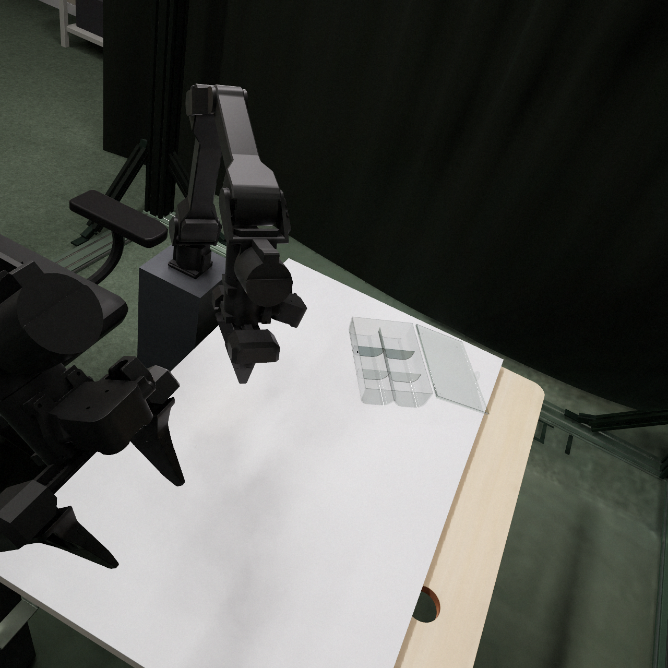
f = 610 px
Tell which is farther away: point column 310, row 213 or the clear divided plastic box at pixel column 383, row 369.
Options: the clear divided plastic box at pixel column 383, row 369 | point column 310, row 213
point column 310, row 213
Tell which is farther away: point column 385, row 46 or point column 47, row 215.
Options: point column 385, row 46 | point column 47, row 215
point column 47, row 215
Tell which is farther away: point column 341, row 263 or point column 27, row 375.
Options: point column 341, row 263 | point column 27, row 375
point column 341, row 263
depth from camera for point column 392, row 27
Options: 1.87m | 1.21m
1.87m
depth of point column 323, row 59
Options: 2.07m | 1.12m
2.07m
How much is the distance from the clear divided plastic box at pixel column 383, row 369 to point column 47, row 215?
Options: 1.68m | 0.78m
1.68m
Estimate, in the real 3D scene, the distance from point column 341, row 263 to point column 323, row 59.
Options: 0.41m | 1.35m | 2.45m | 0.75m
0.75m
how far point column 385, row 46 from point column 27, row 375
Options: 1.78m | 4.24m | 2.75m
1.78m
